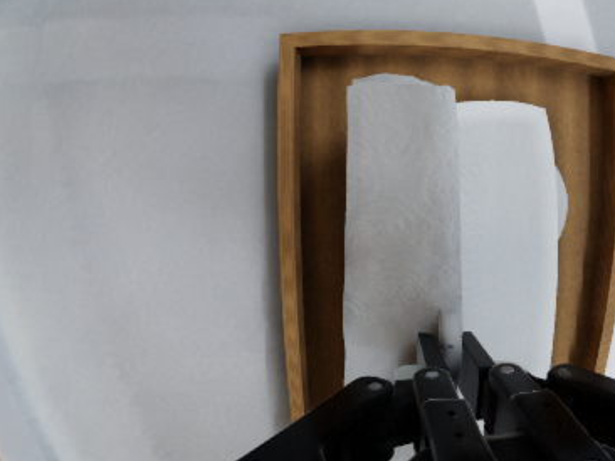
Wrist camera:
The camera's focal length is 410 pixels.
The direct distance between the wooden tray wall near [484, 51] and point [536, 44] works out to 2.9 cm.
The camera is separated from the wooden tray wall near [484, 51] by 17.9 cm.
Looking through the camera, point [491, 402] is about 11.2 cm away.
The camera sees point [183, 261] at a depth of 24.4 cm.
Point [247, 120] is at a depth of 22.7 cm.
